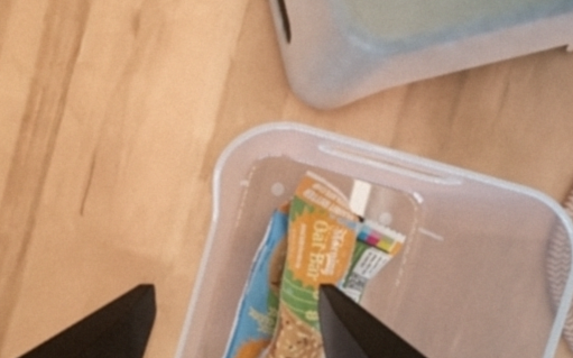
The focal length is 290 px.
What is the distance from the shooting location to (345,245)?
146mm

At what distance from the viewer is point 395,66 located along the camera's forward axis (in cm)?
12.4

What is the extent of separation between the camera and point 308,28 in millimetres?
127

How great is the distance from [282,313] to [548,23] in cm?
16.7

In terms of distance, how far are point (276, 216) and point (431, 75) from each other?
0.112 meters

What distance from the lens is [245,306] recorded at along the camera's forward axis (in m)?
0.169

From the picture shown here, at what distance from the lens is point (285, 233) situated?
16.4 cm

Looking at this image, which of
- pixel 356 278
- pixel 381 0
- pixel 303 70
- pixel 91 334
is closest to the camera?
pixel 91 334

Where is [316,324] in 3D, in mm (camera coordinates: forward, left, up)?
(148, -14, -70)

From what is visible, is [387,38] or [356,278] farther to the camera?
[356,278]

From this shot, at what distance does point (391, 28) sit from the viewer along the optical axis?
4.03 inches

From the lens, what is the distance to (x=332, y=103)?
172 millimetres

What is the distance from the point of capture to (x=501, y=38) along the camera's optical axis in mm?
124

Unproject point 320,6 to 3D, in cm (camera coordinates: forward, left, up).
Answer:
(11.0, -1.2, 6.7)

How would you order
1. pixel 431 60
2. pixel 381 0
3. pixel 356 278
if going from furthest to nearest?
1. pixel 356 278
2. pixel 431 60
3. pixel 381 0

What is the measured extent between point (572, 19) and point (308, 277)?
0.152 meters

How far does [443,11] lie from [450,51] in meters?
0.023

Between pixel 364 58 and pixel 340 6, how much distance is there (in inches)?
0.83

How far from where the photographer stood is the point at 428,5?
103mm

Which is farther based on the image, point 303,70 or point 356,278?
point 356,278

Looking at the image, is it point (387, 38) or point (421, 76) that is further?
point (421, 76)

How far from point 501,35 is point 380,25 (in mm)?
54

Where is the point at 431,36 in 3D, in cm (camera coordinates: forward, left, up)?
(10.5, -5.0, 5.1)
